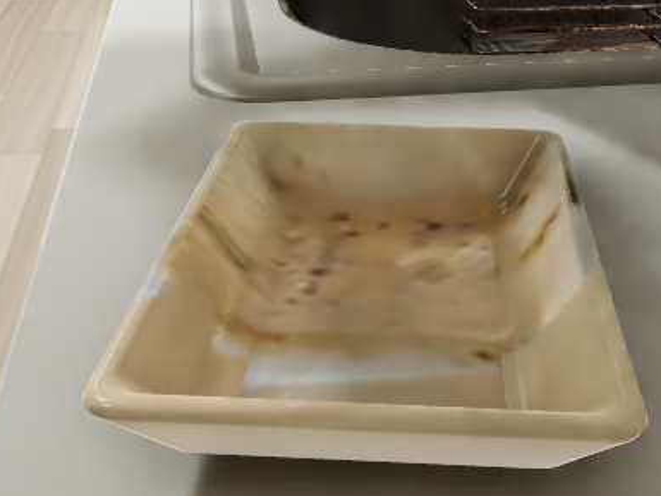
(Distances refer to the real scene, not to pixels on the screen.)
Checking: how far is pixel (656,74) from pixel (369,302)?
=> About 7 in
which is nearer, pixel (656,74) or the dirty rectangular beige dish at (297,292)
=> The dirty rectangular beige dish at (297,292)
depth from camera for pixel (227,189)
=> About 8 in
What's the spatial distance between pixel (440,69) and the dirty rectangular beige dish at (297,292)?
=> About 6 in
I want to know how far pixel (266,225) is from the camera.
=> About 8 in
